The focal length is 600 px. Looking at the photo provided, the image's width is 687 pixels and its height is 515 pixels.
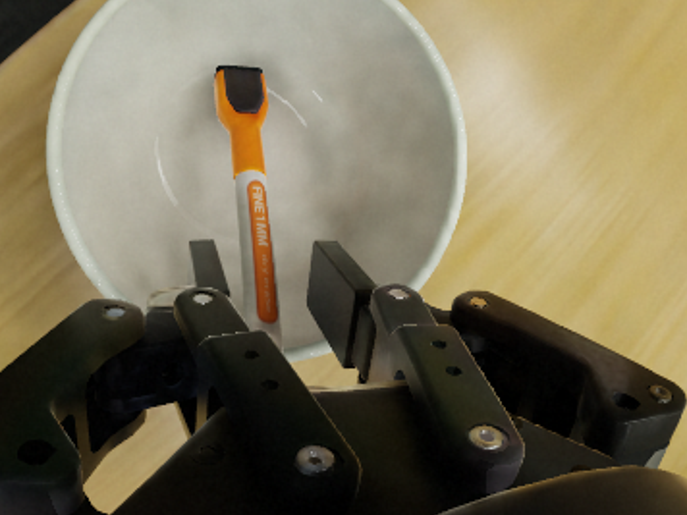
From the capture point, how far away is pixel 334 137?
0.750 ft

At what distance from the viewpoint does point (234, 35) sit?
0.678ft

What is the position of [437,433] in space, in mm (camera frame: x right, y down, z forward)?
(15, 26, 87)

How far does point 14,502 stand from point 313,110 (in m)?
0.187

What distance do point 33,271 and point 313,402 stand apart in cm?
16.7

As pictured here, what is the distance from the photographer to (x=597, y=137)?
28.3 centimetres

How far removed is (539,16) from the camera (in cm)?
26.9

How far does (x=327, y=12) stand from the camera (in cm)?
19.6

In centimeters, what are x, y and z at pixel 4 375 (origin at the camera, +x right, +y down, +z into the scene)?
(-5.4, 2.0, 8.5)

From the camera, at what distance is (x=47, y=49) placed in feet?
0.663

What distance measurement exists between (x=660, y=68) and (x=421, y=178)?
7.67 inches

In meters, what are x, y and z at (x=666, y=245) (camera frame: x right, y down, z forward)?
(0.182, -0.004, 0.304)

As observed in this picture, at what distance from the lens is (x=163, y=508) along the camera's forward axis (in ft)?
0.227

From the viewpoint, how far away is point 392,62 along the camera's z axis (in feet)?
0.656

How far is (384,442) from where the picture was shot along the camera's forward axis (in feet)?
0.294

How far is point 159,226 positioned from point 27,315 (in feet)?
0.213
